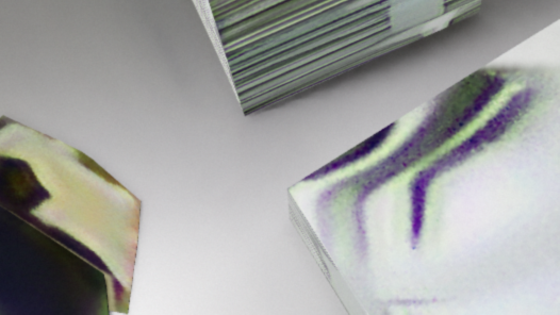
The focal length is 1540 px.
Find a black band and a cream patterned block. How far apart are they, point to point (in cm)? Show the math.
Black band: pixel (2, 272), depth ≈ 94.5 cm
Cream patterned block: pixel (92, 225), depth ≈ 95.1 cm
Gap in the image plane ≈ 6.1 cm
Depth gap = 95.1 - 94.5 = 0.6 cm
Straight-line distance = √(gap in the image plane² + depth gap²) = √(6.1² + 0.6²) = 6.1 cm
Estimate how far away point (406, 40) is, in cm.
95.6
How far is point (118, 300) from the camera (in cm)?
93.6
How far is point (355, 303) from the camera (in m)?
0.822
